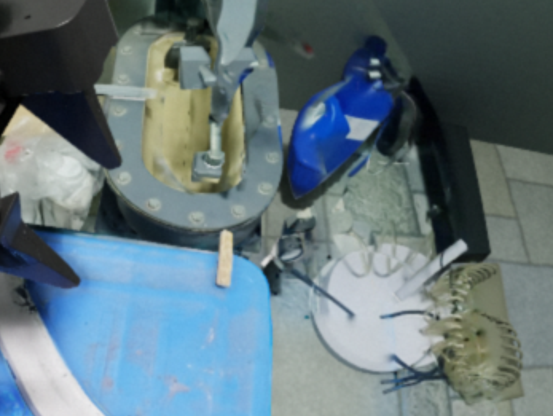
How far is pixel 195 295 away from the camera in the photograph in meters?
0.527

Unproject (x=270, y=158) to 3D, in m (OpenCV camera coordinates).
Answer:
(-0.009, -0.068, 0.796)

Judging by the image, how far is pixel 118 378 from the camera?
1.531 ft

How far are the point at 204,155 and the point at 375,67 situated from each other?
2.160ft

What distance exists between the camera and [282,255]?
91.6 centimetres

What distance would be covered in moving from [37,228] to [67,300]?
8.3cm

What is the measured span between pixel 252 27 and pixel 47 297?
35.3 centimetres

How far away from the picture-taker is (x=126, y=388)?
463 mm

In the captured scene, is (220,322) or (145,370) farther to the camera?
(220,322)

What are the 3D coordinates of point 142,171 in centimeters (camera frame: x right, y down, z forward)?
(-17.5, -4.8, 73.9)

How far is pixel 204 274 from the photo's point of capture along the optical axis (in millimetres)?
540

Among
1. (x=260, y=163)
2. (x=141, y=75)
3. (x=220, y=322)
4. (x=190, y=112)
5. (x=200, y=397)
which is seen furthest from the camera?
(x=190, y=112)

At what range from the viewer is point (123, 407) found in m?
0.453

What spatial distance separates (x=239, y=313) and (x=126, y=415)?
5.60 inches

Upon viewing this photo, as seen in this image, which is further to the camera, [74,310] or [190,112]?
[190,112]

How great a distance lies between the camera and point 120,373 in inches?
18.48

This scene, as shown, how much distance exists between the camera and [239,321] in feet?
1.725
